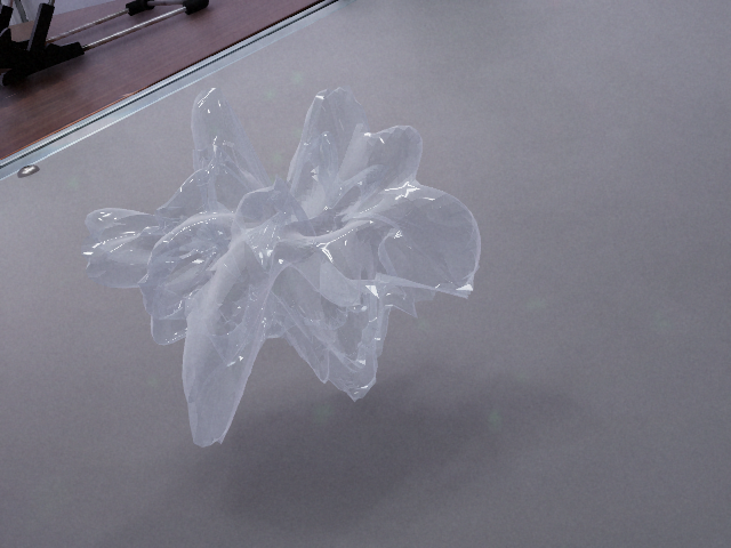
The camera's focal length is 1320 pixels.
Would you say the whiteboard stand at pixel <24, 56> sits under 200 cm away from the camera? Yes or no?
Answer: yes
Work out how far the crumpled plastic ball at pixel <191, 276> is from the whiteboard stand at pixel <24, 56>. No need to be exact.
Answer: 76 cm
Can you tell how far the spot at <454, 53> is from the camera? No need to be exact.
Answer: 56 cm
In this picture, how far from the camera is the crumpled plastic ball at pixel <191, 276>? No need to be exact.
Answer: 24 cm
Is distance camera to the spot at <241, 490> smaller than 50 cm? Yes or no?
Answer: yes
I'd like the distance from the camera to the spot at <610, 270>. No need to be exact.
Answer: 29 cm
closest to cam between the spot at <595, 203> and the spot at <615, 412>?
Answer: the spot at <615, 412>
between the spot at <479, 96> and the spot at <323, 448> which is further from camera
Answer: the spot at <479, 96>
